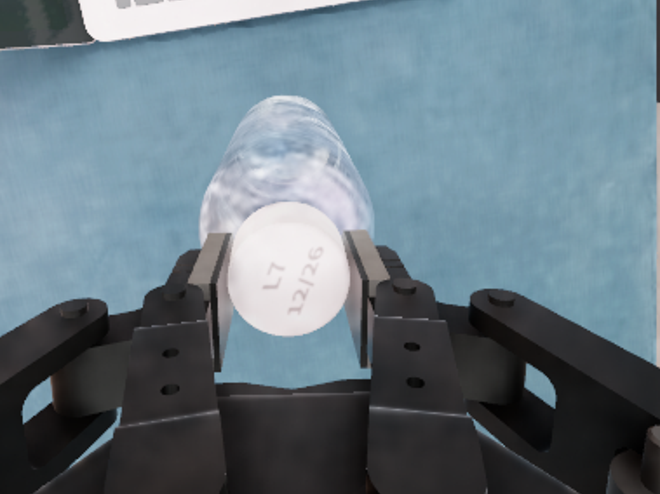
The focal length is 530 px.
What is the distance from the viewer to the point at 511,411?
0.112 m

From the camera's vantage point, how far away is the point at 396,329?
9.0 centimetres

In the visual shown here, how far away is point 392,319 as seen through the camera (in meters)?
0.093

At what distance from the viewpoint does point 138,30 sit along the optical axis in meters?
0.280

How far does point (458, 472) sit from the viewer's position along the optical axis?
0.194 feet

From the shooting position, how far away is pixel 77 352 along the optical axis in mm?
98

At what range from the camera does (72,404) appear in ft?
0.343

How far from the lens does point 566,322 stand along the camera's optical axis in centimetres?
10.4

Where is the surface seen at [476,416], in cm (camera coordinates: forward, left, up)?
(11.6, -2.9, -3.3)

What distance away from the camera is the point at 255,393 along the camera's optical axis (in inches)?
3.37

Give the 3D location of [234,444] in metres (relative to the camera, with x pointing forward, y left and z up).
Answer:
(0.074, 0.013, -0.025)
